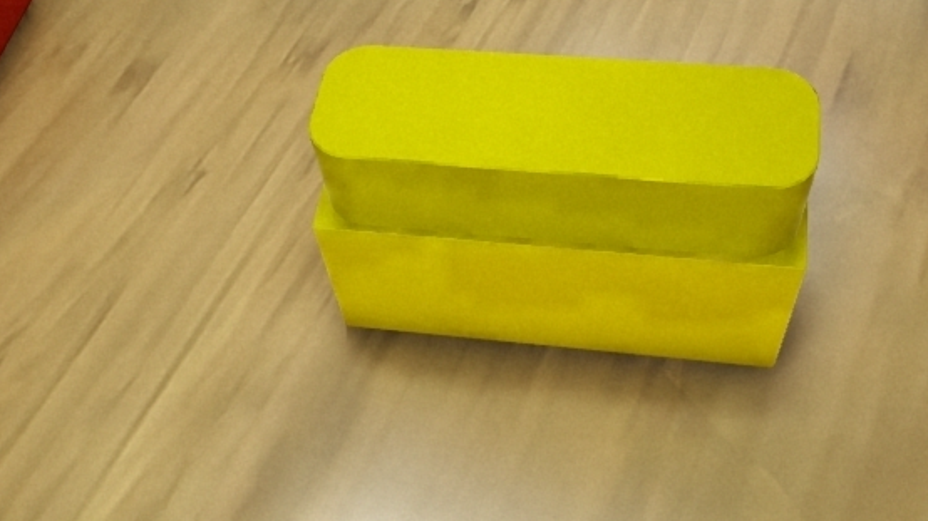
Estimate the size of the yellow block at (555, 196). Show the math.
Physical size ≈ 8.8 cm
Opposite edges: (321, 173), (807, 221)
Size in pixels = √((807 - 321)² + (221 - 173)²) = 488 px
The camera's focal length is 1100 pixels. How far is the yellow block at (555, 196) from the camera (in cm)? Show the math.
Distance = focal length × physical size / size in pixels = 1100 × 8.8 / 488 = 19.8 cm
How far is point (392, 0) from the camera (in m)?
0.302
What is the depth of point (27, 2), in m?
0.312
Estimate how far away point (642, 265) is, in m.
0.210
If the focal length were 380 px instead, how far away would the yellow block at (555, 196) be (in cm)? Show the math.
Distance = focal length × physical size / size in pixels = 380 × 8.8 / 488 = 6.9 cm
